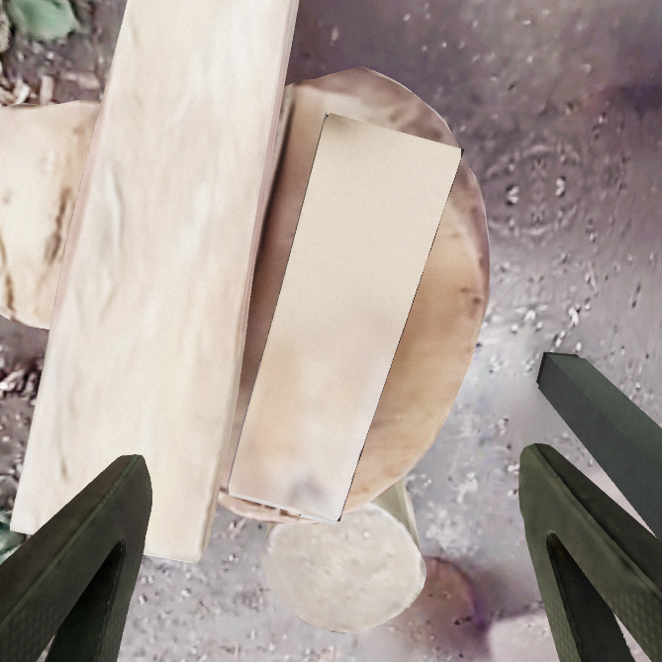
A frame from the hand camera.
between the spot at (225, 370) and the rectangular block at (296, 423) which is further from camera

The rectangular block at (296, 423).

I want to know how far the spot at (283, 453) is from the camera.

21.6 centimetres.

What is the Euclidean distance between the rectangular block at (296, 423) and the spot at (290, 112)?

13.7 centimetres.

